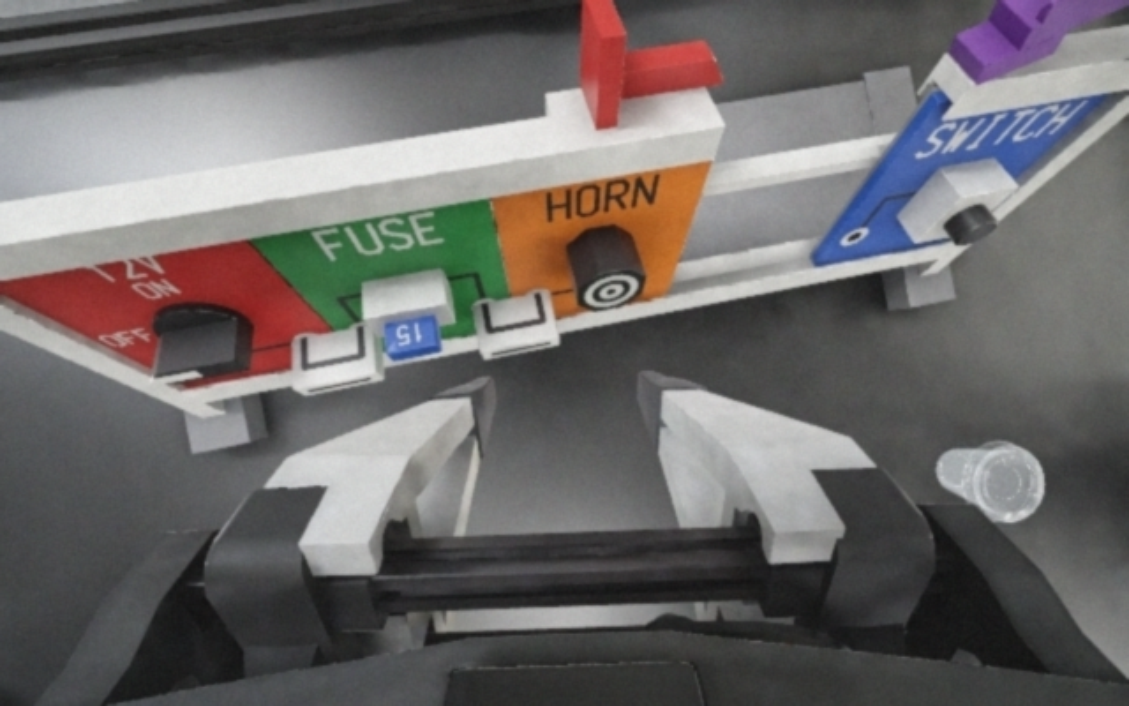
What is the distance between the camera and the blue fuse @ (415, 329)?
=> 18.3cm
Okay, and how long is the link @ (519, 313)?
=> 3.6cm
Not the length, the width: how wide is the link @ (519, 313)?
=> 2.5cm
